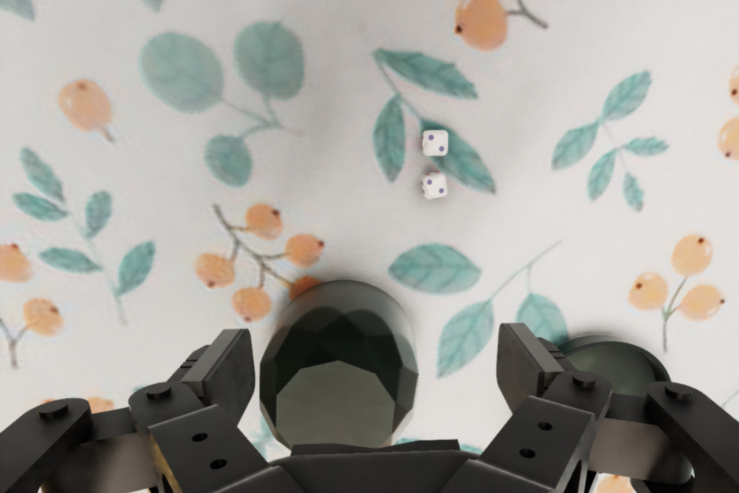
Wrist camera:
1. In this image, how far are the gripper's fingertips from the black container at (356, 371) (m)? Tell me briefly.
About 0.035 m straight-line.
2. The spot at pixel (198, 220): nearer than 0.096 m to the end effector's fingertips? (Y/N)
N.
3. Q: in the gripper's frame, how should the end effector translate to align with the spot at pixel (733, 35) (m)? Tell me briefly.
0.162 m right and 0.110 m up, roughly.
